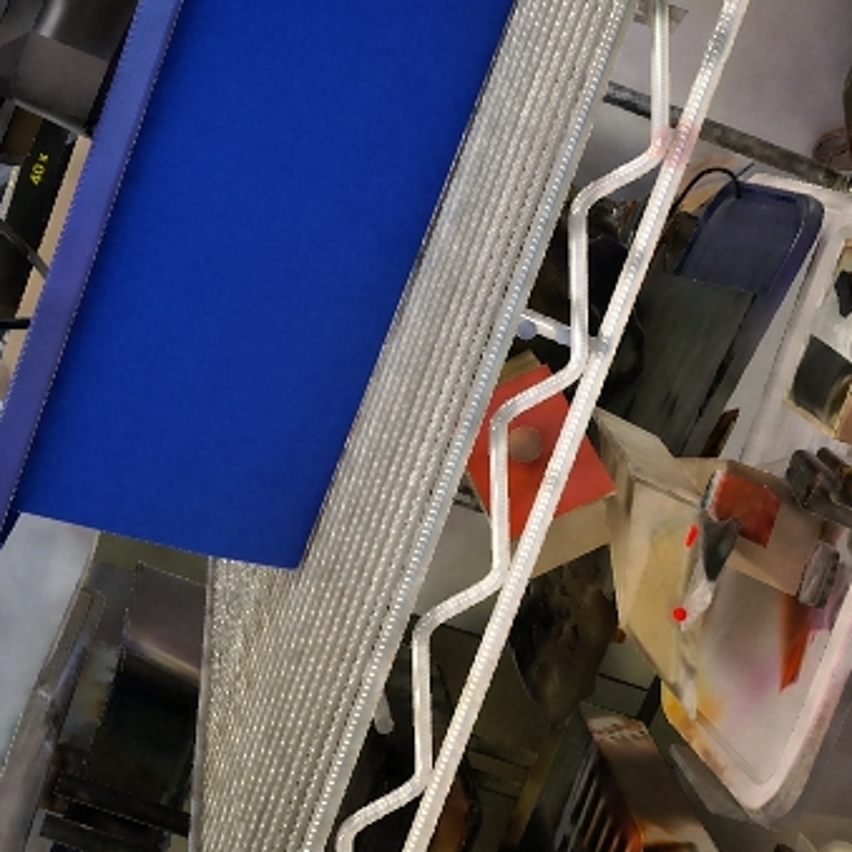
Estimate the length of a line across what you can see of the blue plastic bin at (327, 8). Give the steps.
Actual span ≈ 13.6 cm
Edges: (85, 157), (412, 271)
Apparent span = √((412 - 85)² + (271 - 157)²) = 346 px
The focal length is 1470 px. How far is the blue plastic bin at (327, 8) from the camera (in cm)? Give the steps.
Distance from the camera = focal length · actual span / apparent span = 1470 · 13.6 / 346 = 57.8 cm
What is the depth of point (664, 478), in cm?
106.9
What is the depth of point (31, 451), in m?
0.587
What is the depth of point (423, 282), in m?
0.564
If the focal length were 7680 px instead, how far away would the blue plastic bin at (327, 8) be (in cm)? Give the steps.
Distance from the camera = focal length · actual span / apparent span = 7680 · 13.6 / 346 = 301.9 cm
